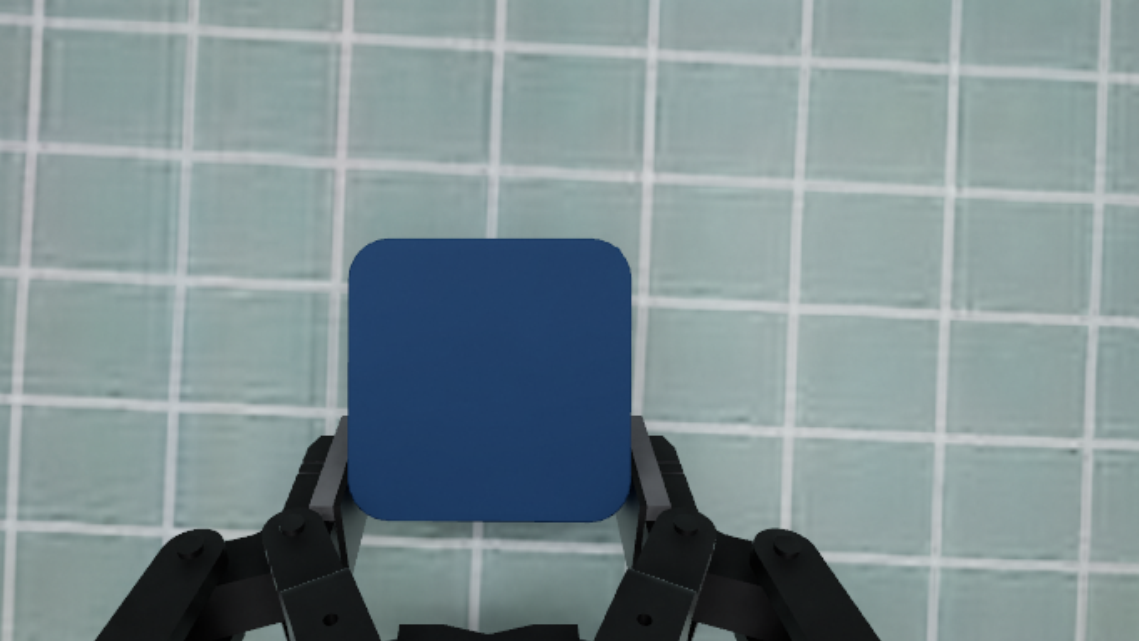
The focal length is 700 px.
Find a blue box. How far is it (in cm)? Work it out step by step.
Position in the image: (446, 329)
Endpoints: (347, 380), (631, 380)
Size in pixels = 631 - 347 = 284 px
True size ~ 6.1 cm
Depth = focal length * true size / size in pixels = 700 * 6.1 / 284 = 15.0 cm
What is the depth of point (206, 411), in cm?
21.6
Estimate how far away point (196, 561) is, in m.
0.13
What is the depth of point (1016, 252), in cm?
22.1
